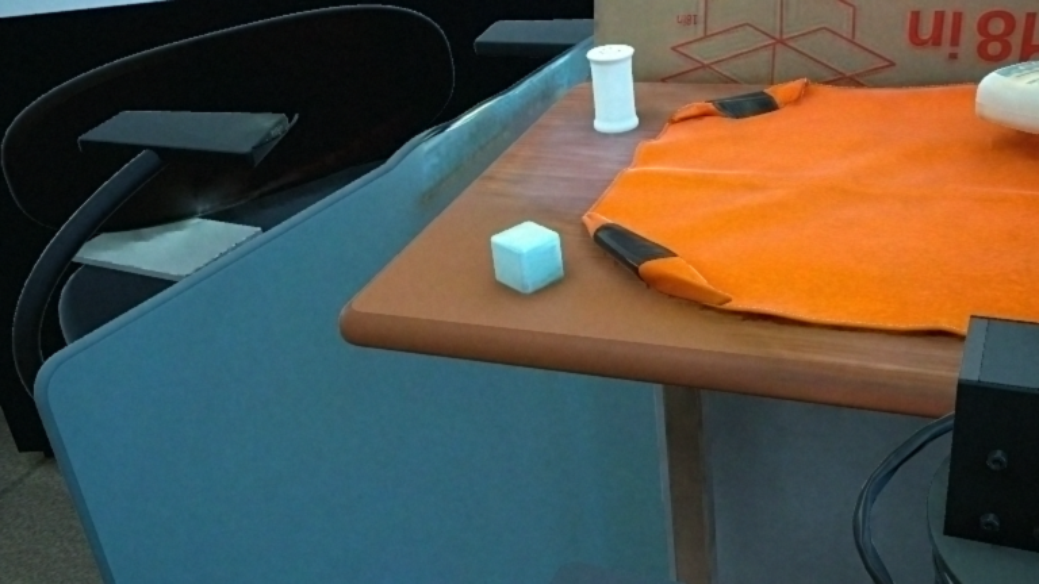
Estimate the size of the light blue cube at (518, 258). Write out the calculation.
Real size ~ 3.3 cm
Opposite edges: (494, 262), (561, 253)
Size in pixels = sqrt((561 - 494)**2 + (262 - 253)**2) = 68 px
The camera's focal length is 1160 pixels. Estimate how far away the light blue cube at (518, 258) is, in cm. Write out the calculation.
Depth = focal length * real size / size in pixels = 1160 * 3.3 / 68 = 56.3 cm
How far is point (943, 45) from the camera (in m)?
0.731
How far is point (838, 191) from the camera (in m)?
0.607
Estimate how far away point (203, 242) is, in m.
1.170
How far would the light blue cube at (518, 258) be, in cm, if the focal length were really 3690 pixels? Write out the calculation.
Depth = focal length * real size / size in pixels = 3690 * 3.3 / 68 = 179.1 cm
